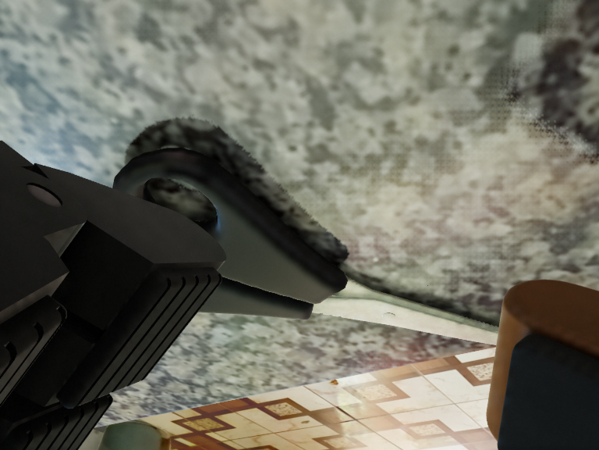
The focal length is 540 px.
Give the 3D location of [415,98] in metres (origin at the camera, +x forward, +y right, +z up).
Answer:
(0.143, 0.030, 0.033)

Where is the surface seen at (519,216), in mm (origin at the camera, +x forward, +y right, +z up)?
(175, 71, 3)

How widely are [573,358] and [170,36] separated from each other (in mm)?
114

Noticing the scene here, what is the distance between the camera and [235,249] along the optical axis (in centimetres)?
18.0

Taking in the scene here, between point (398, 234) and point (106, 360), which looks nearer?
point (106, 360)

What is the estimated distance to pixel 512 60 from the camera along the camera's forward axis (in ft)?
0.433

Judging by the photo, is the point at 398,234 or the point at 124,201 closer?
the point at 124,201

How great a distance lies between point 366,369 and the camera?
270 mm

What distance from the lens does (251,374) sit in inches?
11.27

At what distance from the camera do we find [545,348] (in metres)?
0.071

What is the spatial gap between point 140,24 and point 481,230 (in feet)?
0.400

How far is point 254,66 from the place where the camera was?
0.139 metres

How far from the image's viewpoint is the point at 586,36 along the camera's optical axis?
0.126 m

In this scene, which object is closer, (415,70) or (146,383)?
(415,70)

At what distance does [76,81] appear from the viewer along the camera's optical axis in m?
0.148

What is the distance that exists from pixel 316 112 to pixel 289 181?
2.9 centimetres

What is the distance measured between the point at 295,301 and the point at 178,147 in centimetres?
7.7
